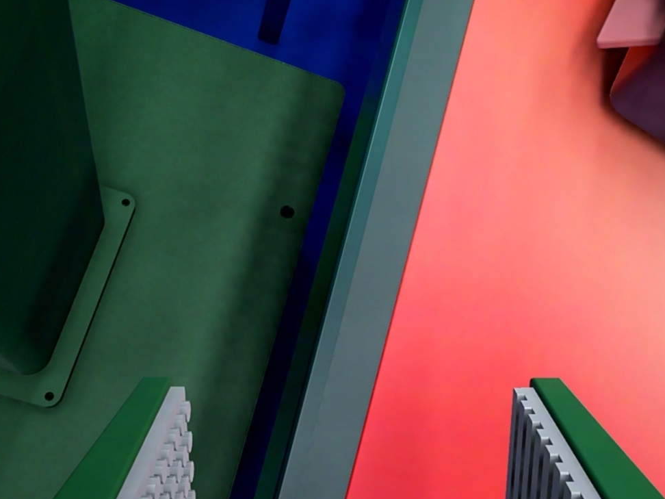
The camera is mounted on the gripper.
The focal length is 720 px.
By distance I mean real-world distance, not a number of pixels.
Operator: What's the as-the-crow-flies distance from point (258,284) to point (624,105)?
Robot: Close to 438 mm.
Operator: Which has the larger distance to the camera, point (257,345) or point (352,90)?
Robot: Point (352,90), by depth.
Operator: I need to know: is point (624,105) nearer the camera than point (50,219) is? Reply YES or NO.
Robot: YES
Operator: Estimate depth: point (555,211).
Robot: Approximately 201 mm.
Operator: So which is further, point (258,284) or point (347,24)?
Robot: Point (347,24), it's more distant.
